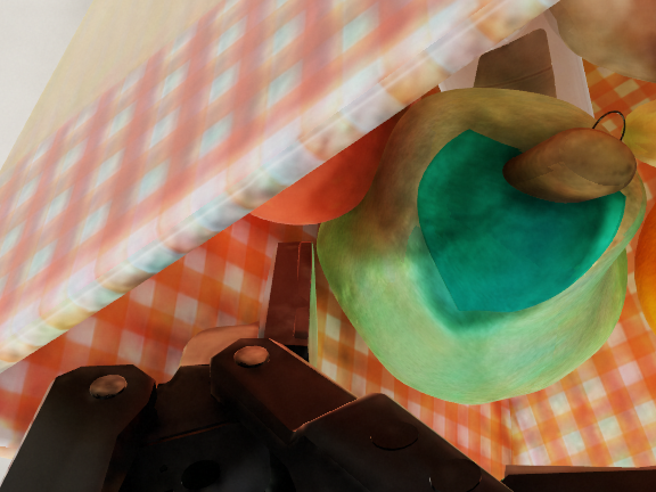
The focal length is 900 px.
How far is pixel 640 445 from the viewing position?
227 millimetres

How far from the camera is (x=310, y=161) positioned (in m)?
0.09

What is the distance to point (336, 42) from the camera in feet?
0.31

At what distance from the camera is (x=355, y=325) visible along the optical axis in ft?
0.62

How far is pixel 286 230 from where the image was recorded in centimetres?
20.0

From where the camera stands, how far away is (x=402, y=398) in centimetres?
21.7

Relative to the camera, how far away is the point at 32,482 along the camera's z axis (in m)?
0.10

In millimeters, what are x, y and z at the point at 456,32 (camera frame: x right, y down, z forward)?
(12, -19, 82)

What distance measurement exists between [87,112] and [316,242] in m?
0.08

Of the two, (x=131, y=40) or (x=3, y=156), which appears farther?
(x=3, y=156)

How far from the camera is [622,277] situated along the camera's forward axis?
19.4cm

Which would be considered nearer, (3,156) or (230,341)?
(230,341)

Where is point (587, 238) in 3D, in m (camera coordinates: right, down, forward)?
(0.043, -0.001, 0.148)

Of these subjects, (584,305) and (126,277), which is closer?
(126,277)

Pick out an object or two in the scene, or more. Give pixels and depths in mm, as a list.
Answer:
- green toy food [475, 186]: 147 mm

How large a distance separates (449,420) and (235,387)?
12.5cm

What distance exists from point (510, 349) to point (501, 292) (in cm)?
1.9

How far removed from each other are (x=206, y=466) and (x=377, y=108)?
0.06 meters
